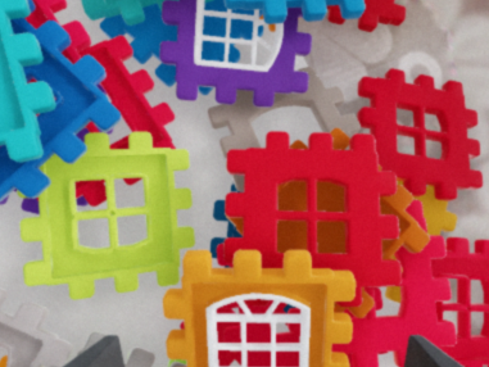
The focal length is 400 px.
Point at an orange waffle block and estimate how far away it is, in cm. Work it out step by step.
Location: (315, 336)
Endpoints: (169, 332), (351, 332)
Span in the image = 351 - 169 = 182 px
True span ≈ 5.5 cm
Distance from the camera = focal length * true span / span in the image = 400 * 5.5 / 182 = 12.1 cm
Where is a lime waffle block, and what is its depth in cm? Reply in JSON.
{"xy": [72, 264], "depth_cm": 13.6}
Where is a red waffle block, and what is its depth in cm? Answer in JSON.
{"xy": [386, 93], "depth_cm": 17.1}
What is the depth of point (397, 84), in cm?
17.4
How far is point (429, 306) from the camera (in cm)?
13.5
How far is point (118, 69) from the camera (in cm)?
15.0
